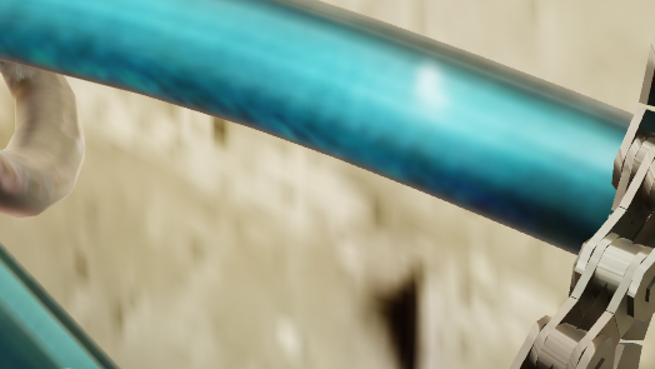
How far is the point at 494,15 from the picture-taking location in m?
1.028

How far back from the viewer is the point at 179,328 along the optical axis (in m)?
1.155

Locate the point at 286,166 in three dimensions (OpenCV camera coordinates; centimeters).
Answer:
(-0.9, -0.4, 109.9)

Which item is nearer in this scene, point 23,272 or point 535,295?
point 23,272

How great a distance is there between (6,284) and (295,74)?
0.133 metres

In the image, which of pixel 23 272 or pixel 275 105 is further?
pixel 275 105

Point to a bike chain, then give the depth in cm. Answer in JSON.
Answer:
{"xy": [613, 270], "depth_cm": 54.6}

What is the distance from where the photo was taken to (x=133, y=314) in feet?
3.825

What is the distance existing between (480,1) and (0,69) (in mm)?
223

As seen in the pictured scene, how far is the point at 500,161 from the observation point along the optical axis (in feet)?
2.017

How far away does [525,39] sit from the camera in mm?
1026

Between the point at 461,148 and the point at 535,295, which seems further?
the point at 535,295

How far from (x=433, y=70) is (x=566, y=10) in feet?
1.283

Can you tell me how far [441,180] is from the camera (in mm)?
622

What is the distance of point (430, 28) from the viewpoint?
3.425 ft

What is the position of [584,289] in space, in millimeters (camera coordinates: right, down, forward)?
(29, 12, 546)

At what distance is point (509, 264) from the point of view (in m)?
1.068

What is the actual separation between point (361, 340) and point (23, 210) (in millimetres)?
371
